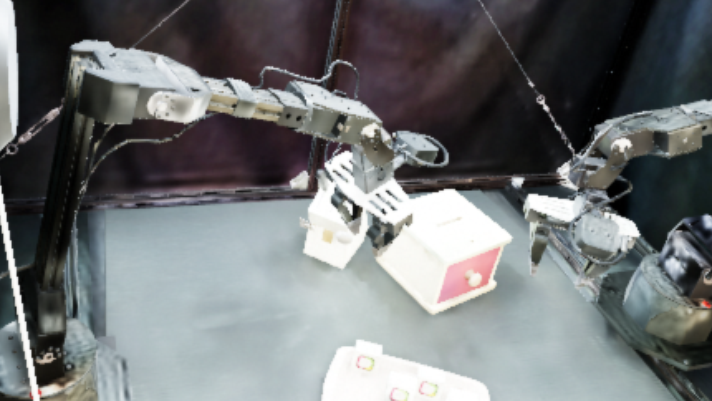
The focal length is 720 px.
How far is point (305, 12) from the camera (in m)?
1.20
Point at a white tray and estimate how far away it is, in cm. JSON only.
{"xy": [365, 390], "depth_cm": 99.1}
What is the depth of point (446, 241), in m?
1.13
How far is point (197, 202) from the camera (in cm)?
129.7
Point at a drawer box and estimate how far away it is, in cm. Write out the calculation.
Pixel: (447, 229)
Edges: (412, 295), (480, 210)
Size in pixels = √((480 − 412)² + (295 − 210)²) = 109 px
True size ≈ 18.4 cm
Distance = focal length × true size ÷ size in pixels = 720 × 18.4 ÷ 109 = 121.5 cm
